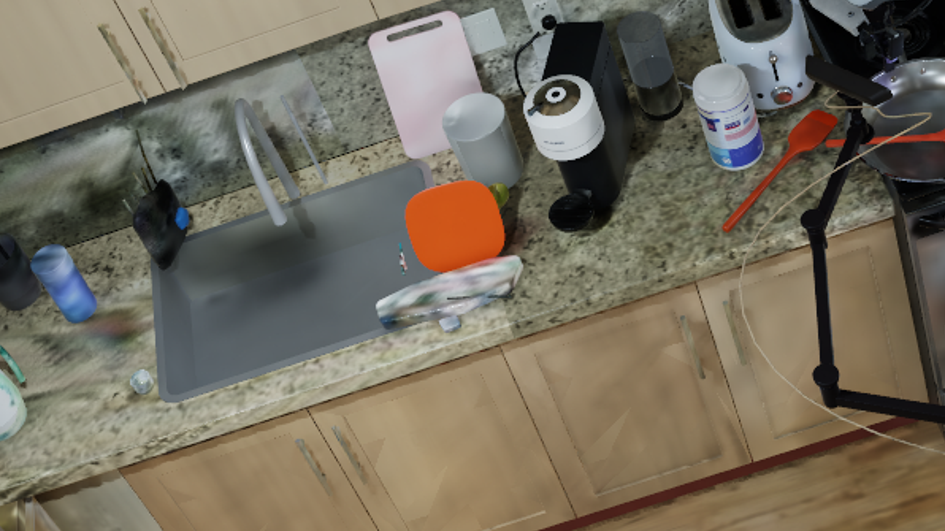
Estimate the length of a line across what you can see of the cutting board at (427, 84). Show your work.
Real size: about 19.6 cm
Edge pixels: (387, 98), (475, 68)
Size in the image = sqrt((475 - 387)^2 + (98 - 68)^2) = 93 px
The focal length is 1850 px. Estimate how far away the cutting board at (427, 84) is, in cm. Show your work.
Distance = focal length * real size / size in the image = 1850 * 19.6 / 93 = 389.9 cm
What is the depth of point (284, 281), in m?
4.044
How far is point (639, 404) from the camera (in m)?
3.850
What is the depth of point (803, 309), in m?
3.732
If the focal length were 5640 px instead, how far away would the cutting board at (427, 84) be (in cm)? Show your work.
Distance = focal length * real size / size in the image = 5640 * 19.6 / 93 = 1188.6 cm
